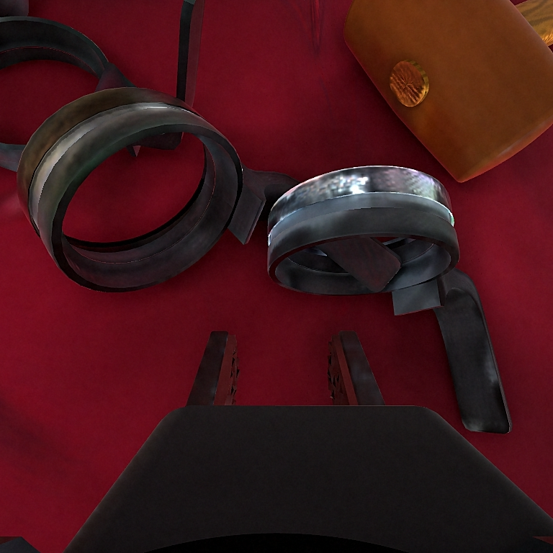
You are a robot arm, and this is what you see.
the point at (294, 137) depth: 19.0 centimetres
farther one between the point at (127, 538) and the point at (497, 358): the point at (497, 358)
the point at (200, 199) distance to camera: 15.2 centimetres
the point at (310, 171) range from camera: 18.6 centimetres
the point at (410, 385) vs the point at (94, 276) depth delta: 4.0 centimetres
